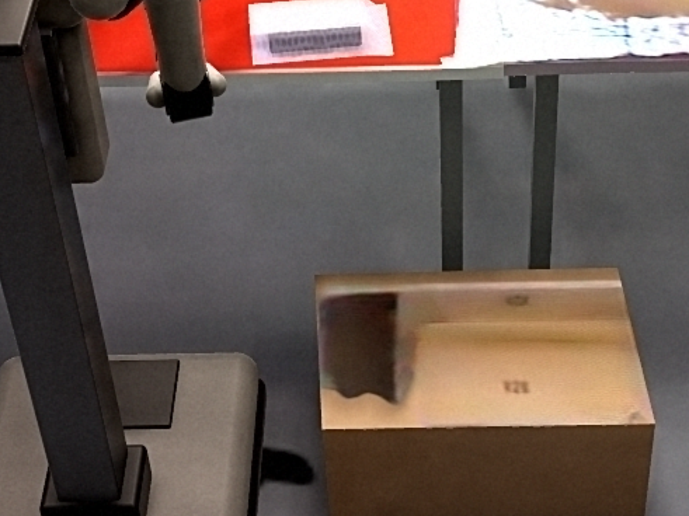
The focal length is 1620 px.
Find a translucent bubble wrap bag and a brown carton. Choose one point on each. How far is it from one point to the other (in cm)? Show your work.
Translucent bubble wrap bag: pixel (288, 24), depth ≈ 270.2 cm
Brown carton: pixel (466, 445), depth ≈ 271.9 cm
Offset in the image plane ≈ 76.8 cm
Depth offset = 271.9 - 270.2 = 1.7 cm
Distance = √(offset in the image plane² + depth offset²) = √(76.8² + 1.7²) = 76.8 cm
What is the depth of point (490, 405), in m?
2.721
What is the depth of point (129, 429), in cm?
280.1
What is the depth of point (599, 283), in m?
2.929
